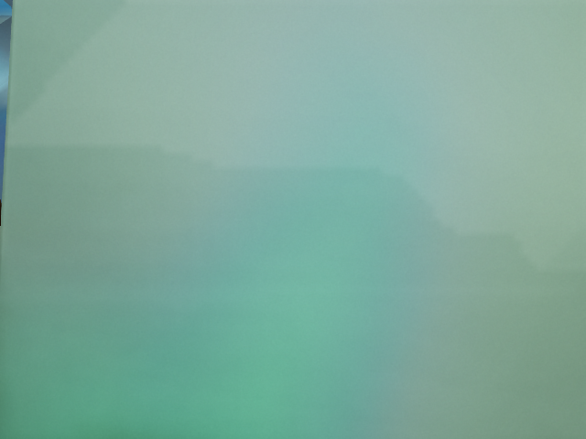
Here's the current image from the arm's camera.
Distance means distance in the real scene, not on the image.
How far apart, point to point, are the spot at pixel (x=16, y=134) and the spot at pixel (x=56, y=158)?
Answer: 0.2 inches.
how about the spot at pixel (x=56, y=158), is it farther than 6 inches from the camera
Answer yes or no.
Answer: No.
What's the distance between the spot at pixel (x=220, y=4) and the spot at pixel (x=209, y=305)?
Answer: 1.3 inches.
